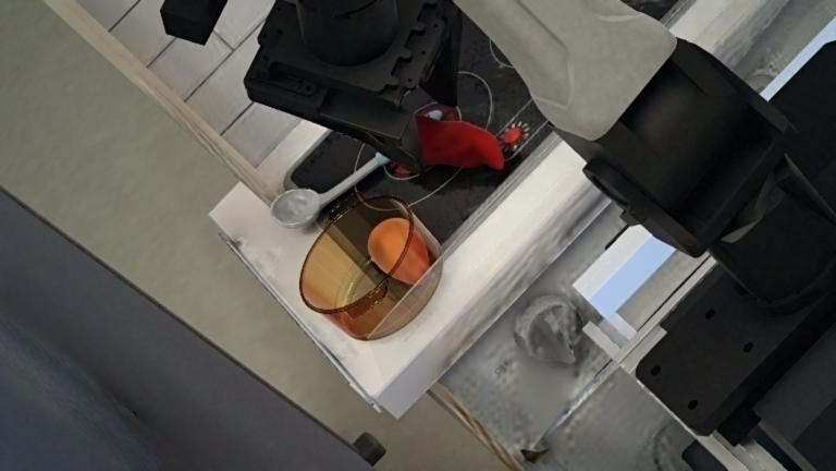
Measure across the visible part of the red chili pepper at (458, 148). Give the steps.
Physical size ≈ 2.8 cm
Endpoints: (457, 166), (460, 121)
Size in pixels = √((460 - 457)² + (166 - 121)²) = 45 px
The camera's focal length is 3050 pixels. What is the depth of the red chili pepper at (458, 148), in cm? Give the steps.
Distance from the camera = focal length · physical size / size in pixels = 3050 · 2.8 / 45 = 189.8 cm
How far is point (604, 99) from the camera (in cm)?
145.9
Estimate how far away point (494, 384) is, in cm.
183.4
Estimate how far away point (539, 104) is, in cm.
149.4
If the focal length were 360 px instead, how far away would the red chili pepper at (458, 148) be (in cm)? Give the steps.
Distance from the camera = focal length · physical size / size in pixels = 360 · 2.8 / 45 = 22.4 cm
